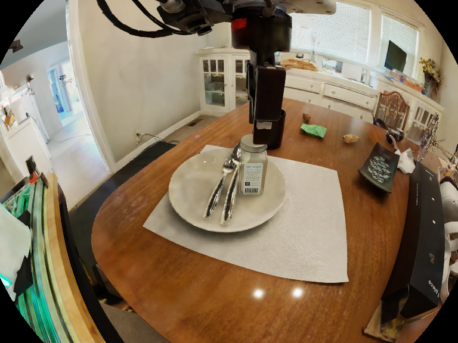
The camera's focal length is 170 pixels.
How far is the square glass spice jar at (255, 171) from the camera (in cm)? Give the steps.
Real span ≈ 4.5 cm
Endpoints: (239, 171), (266, 171)
Apparent span = 266 - 239 = 27 px
Depth = focal length × real span / apparent span = 170 × 4.5 / 27 = 28.3 cm
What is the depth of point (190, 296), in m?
0.187
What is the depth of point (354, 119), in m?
0.664
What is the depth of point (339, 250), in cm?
22.4
